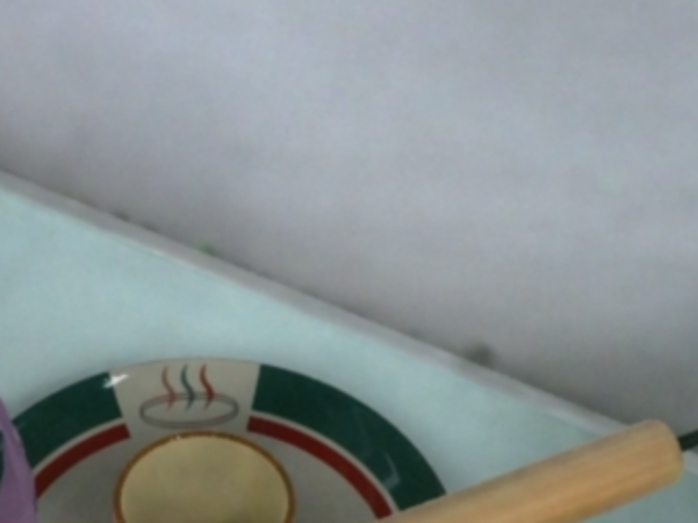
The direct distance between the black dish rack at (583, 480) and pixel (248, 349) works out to 13 inches.
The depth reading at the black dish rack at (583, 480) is 15 inches.
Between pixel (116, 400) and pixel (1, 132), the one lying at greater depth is pixel (1, 132).
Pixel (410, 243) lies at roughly 28 inches from the camera.
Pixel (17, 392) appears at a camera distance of 26 inches.
